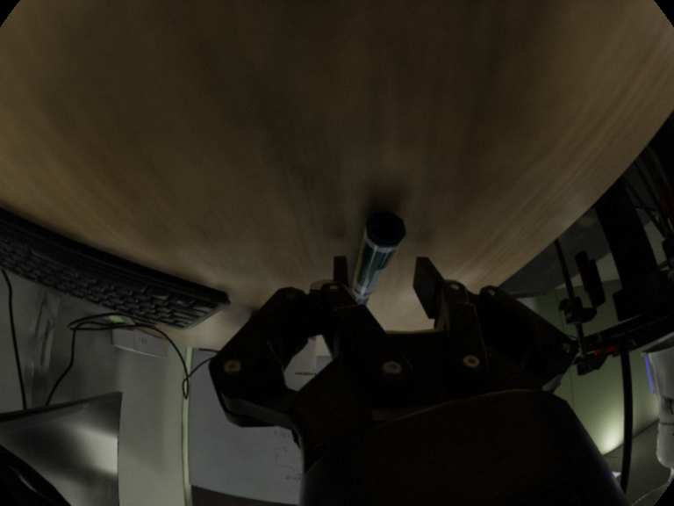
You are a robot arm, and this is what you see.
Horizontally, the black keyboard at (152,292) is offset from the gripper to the left.
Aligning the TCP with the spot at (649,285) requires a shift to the right.
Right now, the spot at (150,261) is 17.9 cm from the gripper tips.
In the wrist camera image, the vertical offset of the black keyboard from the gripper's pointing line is 3.3 cm down.
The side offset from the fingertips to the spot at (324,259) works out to 3.6 cm left.
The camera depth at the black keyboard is 20.4 cm.
